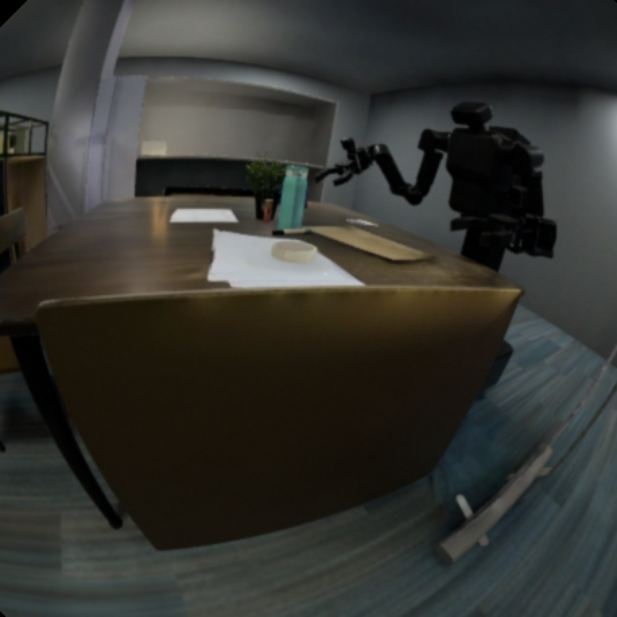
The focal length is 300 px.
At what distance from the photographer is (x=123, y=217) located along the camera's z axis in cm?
89.1

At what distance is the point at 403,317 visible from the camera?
50.3cm

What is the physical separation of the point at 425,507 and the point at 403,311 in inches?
31.41

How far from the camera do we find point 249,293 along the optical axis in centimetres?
37.9

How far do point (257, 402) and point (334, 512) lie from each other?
0.61 meters

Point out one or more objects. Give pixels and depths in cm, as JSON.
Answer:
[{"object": "long grey bar", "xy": [450, 547], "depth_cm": 62.1}, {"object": "masking tape roll", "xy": [307, 255], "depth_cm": 58.2}, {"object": "brown paper envelope", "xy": [375, 241], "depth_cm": 91.1}, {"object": "green potted plant", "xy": [260, 200], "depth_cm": 96.7}, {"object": "white paper sheet", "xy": [209, 218], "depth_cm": 93.0}, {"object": "teal water bottle", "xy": [294, 185], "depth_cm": 79.3}]

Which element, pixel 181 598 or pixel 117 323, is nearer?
pixel 117 323

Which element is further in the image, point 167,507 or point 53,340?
point 167,507

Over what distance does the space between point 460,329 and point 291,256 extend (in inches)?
15.38

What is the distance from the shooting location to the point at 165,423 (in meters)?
0.41

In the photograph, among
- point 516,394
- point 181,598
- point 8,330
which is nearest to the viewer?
point 8,330

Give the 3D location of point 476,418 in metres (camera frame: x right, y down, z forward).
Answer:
(0.837, 0.546, 1.258)

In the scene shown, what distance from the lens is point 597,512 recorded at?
645 mm

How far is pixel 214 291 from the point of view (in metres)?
0.36

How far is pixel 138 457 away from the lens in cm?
41.7

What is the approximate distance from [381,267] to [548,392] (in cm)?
177.2

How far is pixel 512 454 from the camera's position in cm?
103.3

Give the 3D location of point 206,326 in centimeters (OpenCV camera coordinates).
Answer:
(-13.3, 2.3, 37.3)
